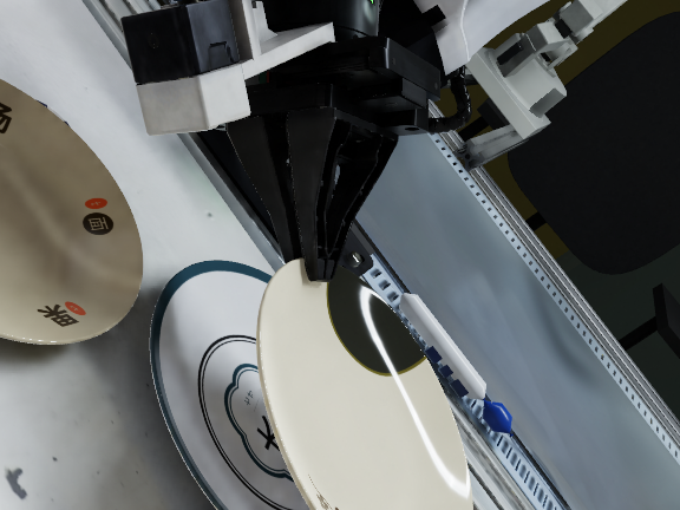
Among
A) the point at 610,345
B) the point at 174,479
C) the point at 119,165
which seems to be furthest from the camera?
the point at 610,345

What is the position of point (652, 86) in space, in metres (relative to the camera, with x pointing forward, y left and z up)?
(1.963, -0.710, 0.383)

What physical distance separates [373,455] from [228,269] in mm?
138

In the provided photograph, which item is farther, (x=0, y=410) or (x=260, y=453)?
(x=260, y=453)

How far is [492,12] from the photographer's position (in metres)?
0.513

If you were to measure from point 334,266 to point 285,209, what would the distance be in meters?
0.039

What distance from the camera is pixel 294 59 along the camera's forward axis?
0.366 m

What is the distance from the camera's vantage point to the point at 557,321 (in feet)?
3.023

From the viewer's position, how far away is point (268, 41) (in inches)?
13.85

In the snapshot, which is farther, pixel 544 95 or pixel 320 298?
pixel 544 95

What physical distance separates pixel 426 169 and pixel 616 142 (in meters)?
1.251

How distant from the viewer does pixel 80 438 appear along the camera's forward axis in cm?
34.1

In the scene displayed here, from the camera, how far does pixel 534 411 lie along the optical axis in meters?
0.718

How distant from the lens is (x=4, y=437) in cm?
31.3

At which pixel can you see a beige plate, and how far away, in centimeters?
(32, 216), 38.8 centimeters

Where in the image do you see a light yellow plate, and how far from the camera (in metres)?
(342, 357), 0.401 metres

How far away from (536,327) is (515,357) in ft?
0.343

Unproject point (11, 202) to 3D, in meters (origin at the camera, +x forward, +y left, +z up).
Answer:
(0.383, 0.152, 0.024)

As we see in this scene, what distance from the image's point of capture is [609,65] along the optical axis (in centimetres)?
196.9
